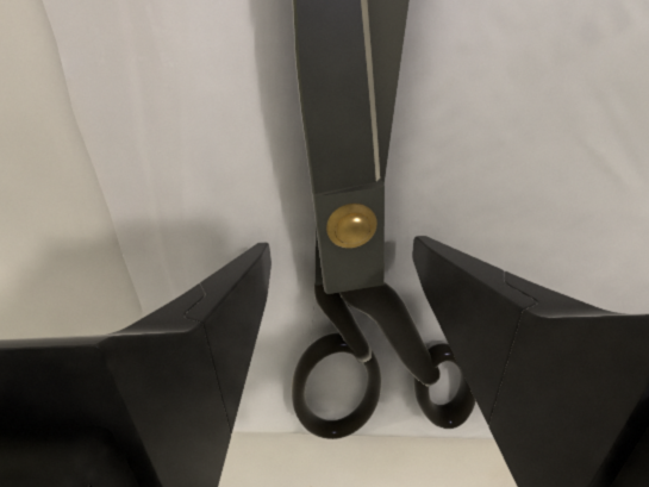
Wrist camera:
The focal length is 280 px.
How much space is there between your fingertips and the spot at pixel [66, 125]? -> 11 centimetres.
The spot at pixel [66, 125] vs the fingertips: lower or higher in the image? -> Higher.
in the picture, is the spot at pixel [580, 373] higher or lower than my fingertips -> Lower.
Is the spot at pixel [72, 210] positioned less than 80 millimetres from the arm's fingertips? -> No.
